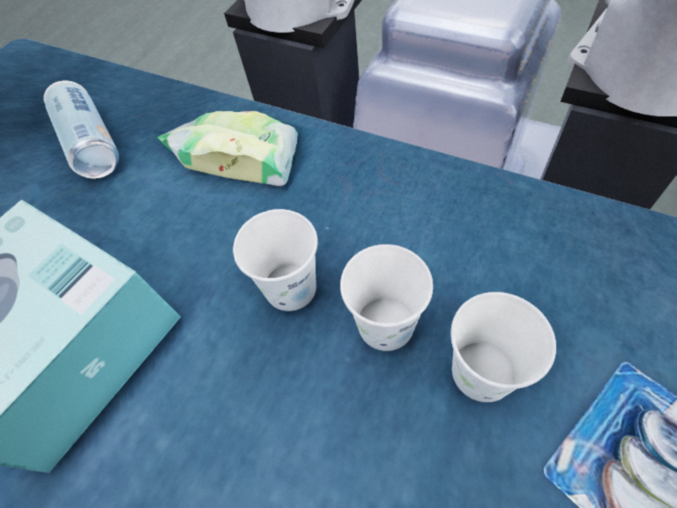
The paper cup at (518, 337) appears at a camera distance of 0.371 m.
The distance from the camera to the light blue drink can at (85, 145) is 0.526 m.
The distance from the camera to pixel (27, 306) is 0.369 m.
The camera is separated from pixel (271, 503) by 0.361 m.
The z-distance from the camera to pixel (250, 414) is 0.399 m.
